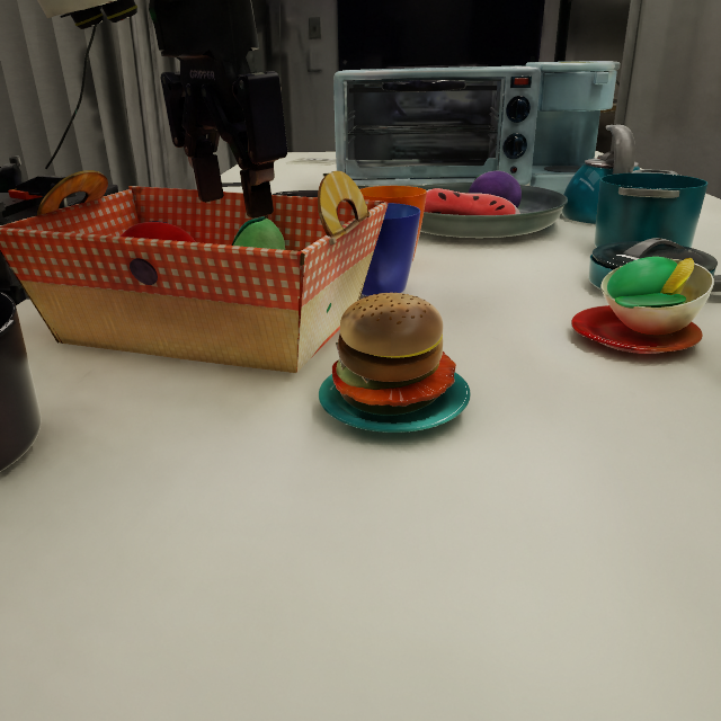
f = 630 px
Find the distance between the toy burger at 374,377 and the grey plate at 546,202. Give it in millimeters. They're about 644 millimeters apart.
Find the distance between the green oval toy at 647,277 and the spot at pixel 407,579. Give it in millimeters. They're about 334 millimeters apart.
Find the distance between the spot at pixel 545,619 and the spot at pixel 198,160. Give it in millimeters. They're about 448 millimeters apart.
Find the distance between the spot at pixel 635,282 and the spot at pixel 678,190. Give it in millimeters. They're about 251 millimeters apart.
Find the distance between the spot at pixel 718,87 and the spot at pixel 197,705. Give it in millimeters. They're about 2042 millimeters apart.
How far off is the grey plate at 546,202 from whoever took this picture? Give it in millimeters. Somewhere near 916 millimeters.
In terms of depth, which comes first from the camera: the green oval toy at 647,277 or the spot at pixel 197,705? The spot at pixel 197,705 is the nearer one.
